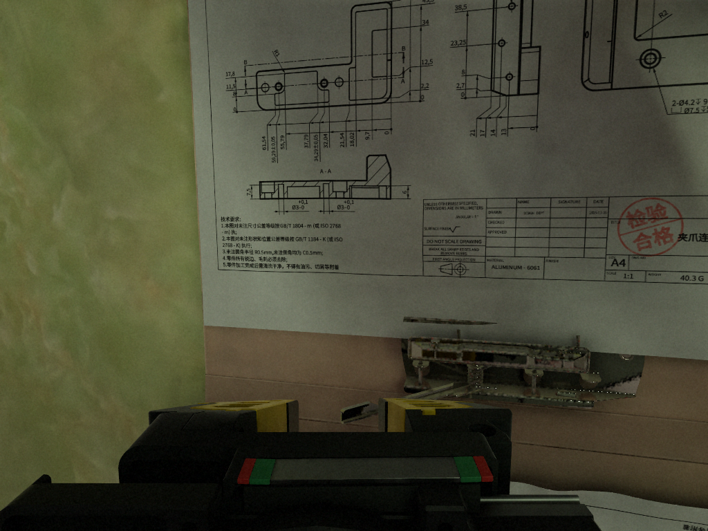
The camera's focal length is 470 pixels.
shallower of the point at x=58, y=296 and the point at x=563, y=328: point at x=563, y=328
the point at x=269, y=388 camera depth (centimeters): 23.9
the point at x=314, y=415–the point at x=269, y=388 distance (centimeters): 2.7
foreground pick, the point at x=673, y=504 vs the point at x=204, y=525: point at x=204, y=525
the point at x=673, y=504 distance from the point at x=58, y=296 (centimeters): 32.1
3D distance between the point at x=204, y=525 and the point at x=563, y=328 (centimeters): 16.8
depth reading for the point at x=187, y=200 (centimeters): 23.9
